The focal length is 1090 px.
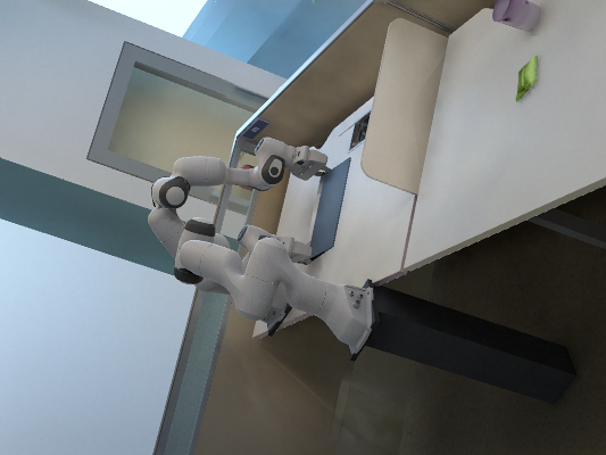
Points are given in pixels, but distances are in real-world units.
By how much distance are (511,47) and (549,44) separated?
0.23 meters

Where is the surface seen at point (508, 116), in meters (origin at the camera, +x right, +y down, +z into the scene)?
(0.543, -0.292, 2.879)

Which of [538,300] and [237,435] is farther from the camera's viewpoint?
[237,435]

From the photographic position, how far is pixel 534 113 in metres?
2.74

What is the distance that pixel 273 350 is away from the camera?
4.51 m

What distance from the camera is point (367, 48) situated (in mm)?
3741

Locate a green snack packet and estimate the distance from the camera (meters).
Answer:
[529, 79], 2.803 meters

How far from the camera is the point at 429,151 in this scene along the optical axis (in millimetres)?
3321

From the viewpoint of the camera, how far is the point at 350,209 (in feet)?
12.57

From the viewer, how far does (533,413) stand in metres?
3.71

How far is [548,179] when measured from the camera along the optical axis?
8.431 feet

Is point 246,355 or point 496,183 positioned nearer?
point 496,183

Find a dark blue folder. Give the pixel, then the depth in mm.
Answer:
(316, 238), 4038 mm

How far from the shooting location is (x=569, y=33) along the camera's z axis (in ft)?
8.88

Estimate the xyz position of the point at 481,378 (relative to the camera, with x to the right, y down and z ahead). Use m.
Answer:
(0.576, 0.486, 3.520)

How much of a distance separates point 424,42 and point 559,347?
3.624 feet

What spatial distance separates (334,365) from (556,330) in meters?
1.14

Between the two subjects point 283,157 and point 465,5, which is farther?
point 283,157

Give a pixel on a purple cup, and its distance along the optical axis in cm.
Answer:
(505, 15), 286.8 cm

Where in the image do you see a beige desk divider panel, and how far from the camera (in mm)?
(400, 139), 3331 mm

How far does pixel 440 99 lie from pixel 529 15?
54.5 centimetres
